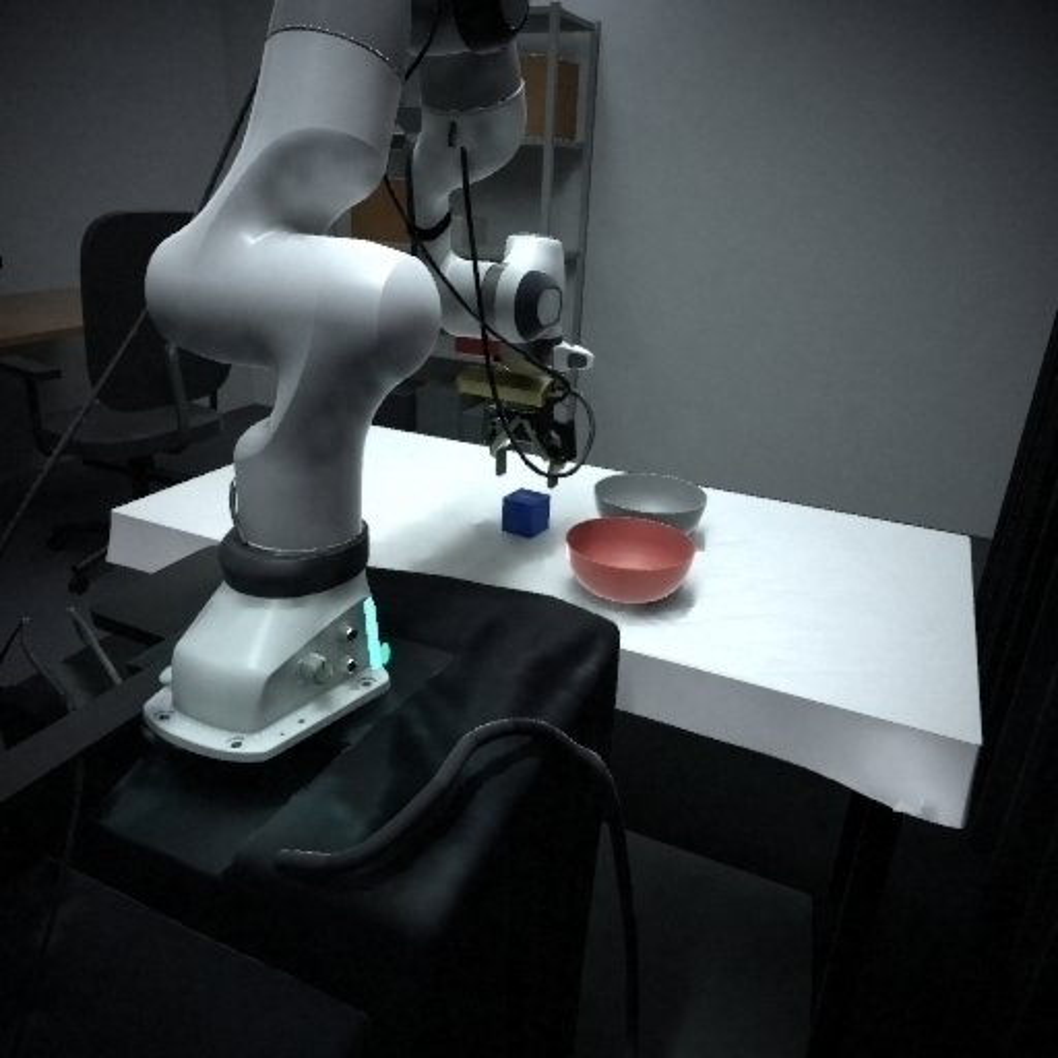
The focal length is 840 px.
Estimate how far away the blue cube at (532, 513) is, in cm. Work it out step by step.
Real size ≈ 7.3 cm
Opposite edges: (502, 511), (549, 515)
Size in pixels = √((549 - 502)² + (515 - 511)²) = 47 px
Distance = focal length · real size / size in pixels = 840 · 7.3 / 47 = 130.5 cm
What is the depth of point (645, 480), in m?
1.361
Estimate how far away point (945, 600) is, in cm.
113.7
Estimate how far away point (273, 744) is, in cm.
67.3
